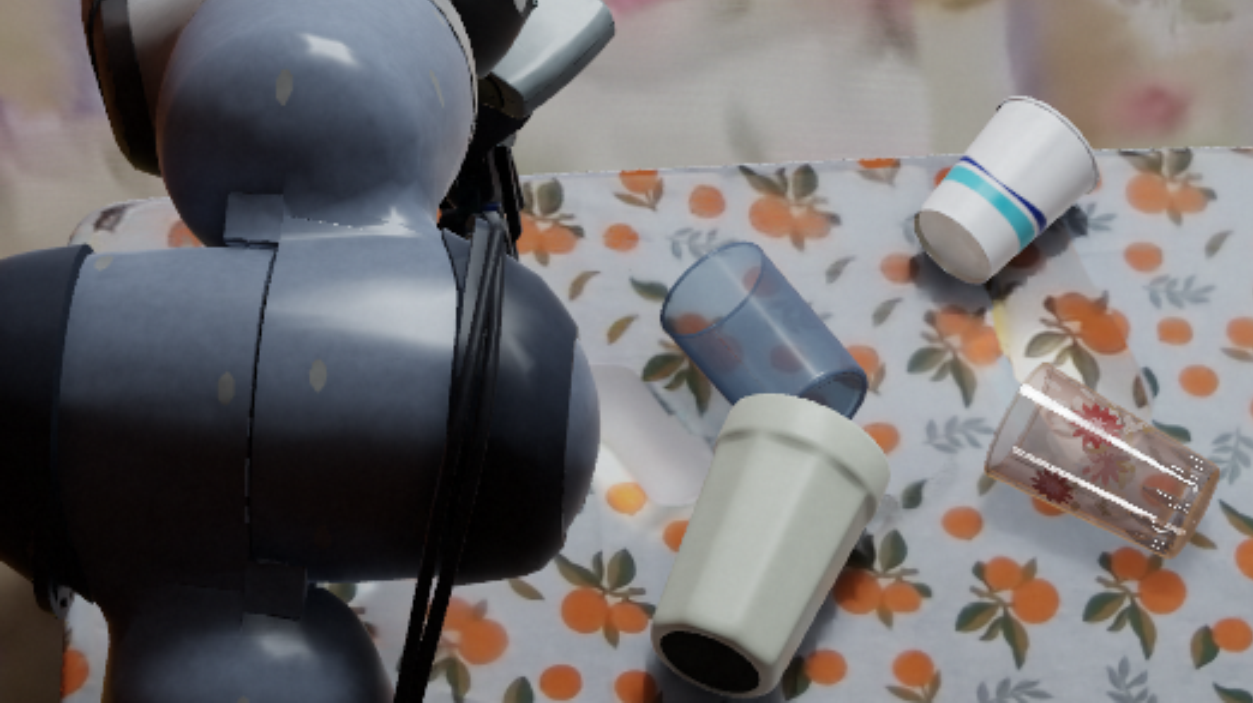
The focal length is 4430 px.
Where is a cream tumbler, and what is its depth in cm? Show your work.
Location: (742, 569)
Endpoints: (692, 683), (830, 408)
Apparent size = √((830 − 692)² + (683 − 408)²) = 308 px
True size ≈ 15.3 cm
Distance from the camera = focal length × true size / apparent size = 4430 × 15.3 / 308 = 220.1 cm
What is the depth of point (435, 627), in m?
1.444
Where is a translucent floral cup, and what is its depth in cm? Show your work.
Location: (1057, 425)
Endpoints: (1005, 412), (1204, 512)
Apparent size = √((1204 − 1005)² + (512 − 412)²) = 223 px
True size ≈ 11.5 cm
Distance from the camera = focal length × true size / apparent size = 4430 × 11.5 / 223 = 228.5 cm
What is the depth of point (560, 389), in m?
1.447
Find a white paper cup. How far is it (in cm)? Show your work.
Location: (1047, 159)
Endpoints: (933, 260), (1070, 123)
Apparent size = √((1070 − 933)² + (260 − 123)²) = 194 px
True size ≈ 10.4 cm
Distance from the camera = focal length × true size / apparent size = 4430 × 10.4 / 194 = 237.5 cm
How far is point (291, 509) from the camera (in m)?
1.436
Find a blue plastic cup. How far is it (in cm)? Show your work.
Location: (730, 334)
Endpoints: (717, 390), (810, 307)
Apparent size = √((810 − 717)² + (390 − 307)²) = 125 px
True size ≈ 6.4 cm
Distance from the camera = focal length × true size / apparent size = 4430 × 6.4 / 125 = 226.8 cm
